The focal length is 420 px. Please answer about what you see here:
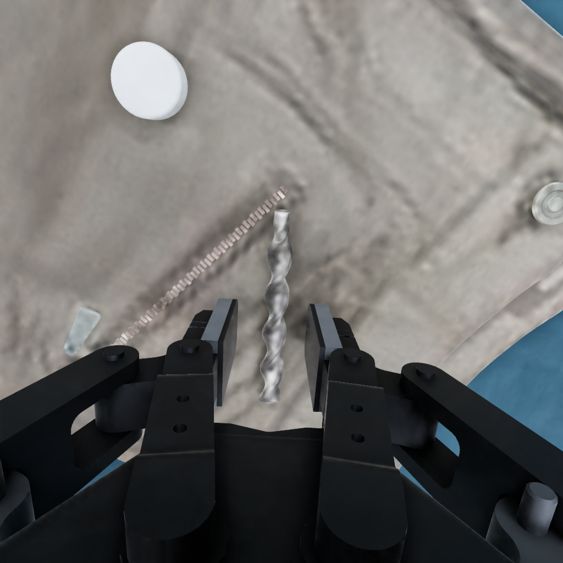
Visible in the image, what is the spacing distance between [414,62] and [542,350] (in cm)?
14.3

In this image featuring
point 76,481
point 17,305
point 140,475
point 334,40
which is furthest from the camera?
point 17,305

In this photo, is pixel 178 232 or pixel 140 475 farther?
pixel 178 232

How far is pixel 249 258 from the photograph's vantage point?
15.6cm

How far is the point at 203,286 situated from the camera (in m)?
0.160

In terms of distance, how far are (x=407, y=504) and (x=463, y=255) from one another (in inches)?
4.25

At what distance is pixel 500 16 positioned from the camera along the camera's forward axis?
132mm

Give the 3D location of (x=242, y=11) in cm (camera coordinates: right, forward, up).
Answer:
(-1.2, 12.8, 8.2)

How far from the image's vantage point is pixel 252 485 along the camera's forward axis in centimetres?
7.2

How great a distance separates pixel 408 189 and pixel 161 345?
0.363 feet

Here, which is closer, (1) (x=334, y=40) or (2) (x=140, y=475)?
(2) (x=140, y=475)

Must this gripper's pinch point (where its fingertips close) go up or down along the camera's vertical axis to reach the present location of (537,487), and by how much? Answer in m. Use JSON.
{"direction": "down", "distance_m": 0.018}

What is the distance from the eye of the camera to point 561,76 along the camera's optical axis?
0.451ft

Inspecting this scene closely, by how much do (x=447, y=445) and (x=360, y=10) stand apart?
196mm

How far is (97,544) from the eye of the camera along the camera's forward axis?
0.060 metres

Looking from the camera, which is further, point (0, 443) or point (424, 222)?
point (424, 222)

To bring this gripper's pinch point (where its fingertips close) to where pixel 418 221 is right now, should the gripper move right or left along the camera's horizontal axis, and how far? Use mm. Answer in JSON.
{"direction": "right", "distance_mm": 53}

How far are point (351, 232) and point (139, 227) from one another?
0.076m

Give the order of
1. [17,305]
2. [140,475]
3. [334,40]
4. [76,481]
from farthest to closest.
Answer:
[17,305] → [334,40] → [76,481] → [140,475]

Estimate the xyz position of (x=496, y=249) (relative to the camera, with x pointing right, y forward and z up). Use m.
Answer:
(0.079, 0.155, 0.012)

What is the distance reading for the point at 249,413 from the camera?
18.0cm

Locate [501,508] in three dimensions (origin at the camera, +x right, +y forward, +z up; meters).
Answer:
(0.041, 0.079, -0.042)

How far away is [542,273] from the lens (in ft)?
0.522

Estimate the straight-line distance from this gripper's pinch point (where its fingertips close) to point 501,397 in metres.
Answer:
0.128

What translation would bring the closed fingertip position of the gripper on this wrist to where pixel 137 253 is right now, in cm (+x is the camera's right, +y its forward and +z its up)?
(-4.9, 0.0, 2.9)

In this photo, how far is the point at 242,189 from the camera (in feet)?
0.484

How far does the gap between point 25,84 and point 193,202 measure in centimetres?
6.6
